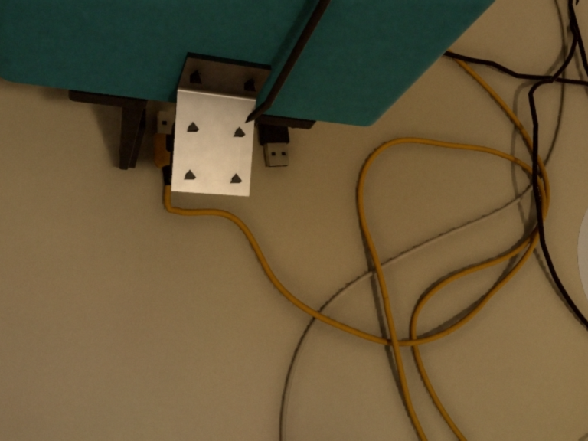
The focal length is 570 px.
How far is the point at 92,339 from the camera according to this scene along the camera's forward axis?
0.889 feet

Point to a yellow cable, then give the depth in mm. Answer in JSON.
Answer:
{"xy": [425, 298], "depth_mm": 337}

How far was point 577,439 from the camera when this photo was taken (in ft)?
1.203

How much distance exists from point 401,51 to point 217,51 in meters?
0.059

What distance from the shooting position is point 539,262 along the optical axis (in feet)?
1.249

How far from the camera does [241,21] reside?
0.165 metres

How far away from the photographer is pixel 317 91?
20.3 cm

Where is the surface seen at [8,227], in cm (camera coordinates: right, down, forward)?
(-13.1, 0.3, 26.6)

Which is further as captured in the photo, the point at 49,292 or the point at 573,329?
the point at 573,329

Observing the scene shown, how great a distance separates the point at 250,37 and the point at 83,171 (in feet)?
0.480

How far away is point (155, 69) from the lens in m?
0.183

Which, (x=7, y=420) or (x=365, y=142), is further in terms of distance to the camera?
(x=365, y=142)

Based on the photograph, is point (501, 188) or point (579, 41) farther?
point (579, 41)

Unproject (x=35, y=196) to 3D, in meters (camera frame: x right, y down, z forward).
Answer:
(-0.122, -0.011, 0.273)

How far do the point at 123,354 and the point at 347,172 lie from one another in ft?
0.519

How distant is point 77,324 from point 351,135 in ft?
0.601

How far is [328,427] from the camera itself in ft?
1.004

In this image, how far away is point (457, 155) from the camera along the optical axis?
371 mm

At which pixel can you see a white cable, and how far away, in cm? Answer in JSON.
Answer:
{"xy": [421, 245], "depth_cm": 34.4}
